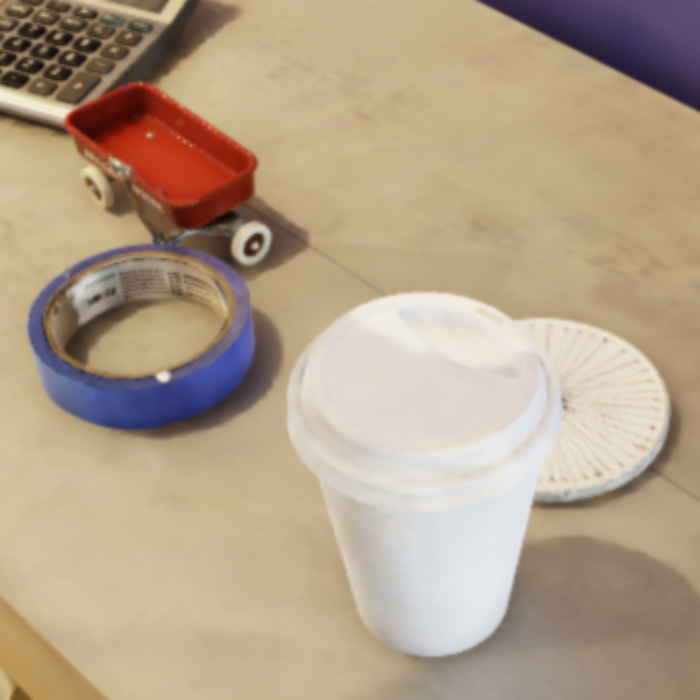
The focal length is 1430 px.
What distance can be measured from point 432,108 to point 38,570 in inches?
13.68

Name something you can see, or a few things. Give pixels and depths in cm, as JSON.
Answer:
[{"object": "red toy cart", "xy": [120, 126], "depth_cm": 73.4}, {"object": "blue masking tape", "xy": [110, 269], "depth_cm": 65.7}]

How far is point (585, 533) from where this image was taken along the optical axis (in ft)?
1.827

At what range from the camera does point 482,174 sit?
733 mm

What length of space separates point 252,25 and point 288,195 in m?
0.163

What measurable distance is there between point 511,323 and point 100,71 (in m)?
0.390

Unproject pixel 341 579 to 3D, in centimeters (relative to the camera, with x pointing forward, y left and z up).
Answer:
(54.8, 0.3, -8.8)

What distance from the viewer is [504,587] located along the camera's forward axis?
50.5 centimetres

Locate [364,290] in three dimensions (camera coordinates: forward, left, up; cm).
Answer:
(67.2, -0.7, 2.8)

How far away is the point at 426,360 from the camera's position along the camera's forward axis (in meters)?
0.463

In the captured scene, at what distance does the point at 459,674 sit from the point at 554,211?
0.277 m

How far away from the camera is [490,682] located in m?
0.509

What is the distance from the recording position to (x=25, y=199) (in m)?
0.735

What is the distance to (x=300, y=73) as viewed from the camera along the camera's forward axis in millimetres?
808

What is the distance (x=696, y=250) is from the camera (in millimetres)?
681
